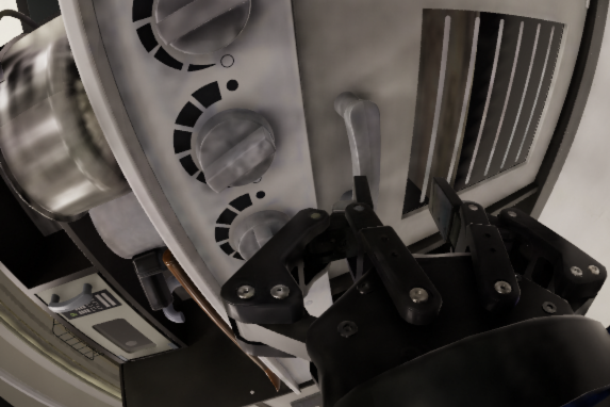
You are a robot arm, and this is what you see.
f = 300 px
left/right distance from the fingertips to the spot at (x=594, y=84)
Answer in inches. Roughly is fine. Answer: Right 13 in.
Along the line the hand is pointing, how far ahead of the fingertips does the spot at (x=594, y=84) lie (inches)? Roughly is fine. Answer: Roughly 7 in.
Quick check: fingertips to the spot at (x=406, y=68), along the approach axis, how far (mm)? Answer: Roughly 37 mm.
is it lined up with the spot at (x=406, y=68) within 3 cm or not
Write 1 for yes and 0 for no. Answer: 0
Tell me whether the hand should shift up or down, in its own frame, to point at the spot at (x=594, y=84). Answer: Up.
